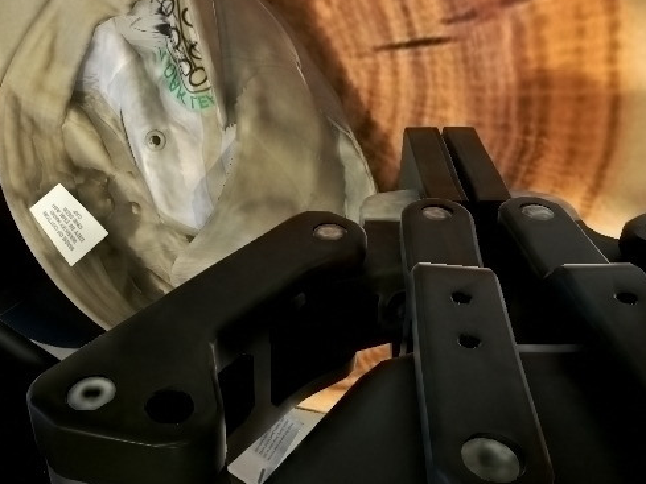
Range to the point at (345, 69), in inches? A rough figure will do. roughly 11 in
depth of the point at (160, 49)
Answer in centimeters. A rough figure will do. roughly 31 cm
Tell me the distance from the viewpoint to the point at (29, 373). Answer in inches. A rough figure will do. roughly 15 in
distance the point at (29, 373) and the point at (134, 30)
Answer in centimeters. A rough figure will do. roughly 19 cm
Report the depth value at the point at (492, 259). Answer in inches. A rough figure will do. roughly 5 in
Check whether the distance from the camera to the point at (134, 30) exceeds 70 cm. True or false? false
